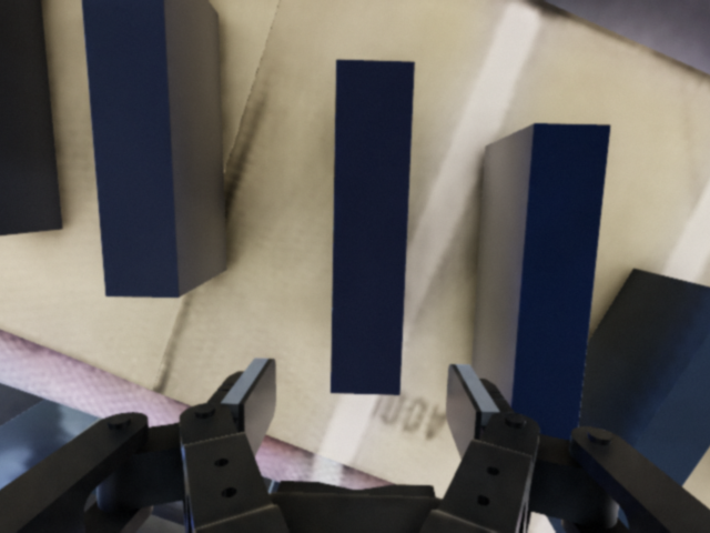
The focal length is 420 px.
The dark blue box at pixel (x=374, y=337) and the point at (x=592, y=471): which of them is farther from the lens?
The dark blue box at pixel (x=374, y=337).
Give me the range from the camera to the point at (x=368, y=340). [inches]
7.9 inches.
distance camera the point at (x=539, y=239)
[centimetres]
19.1 centimetres.
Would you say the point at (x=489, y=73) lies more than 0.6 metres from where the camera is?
No.
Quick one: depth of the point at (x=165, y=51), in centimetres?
18.2 centimetres.
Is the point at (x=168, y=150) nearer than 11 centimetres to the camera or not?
No.
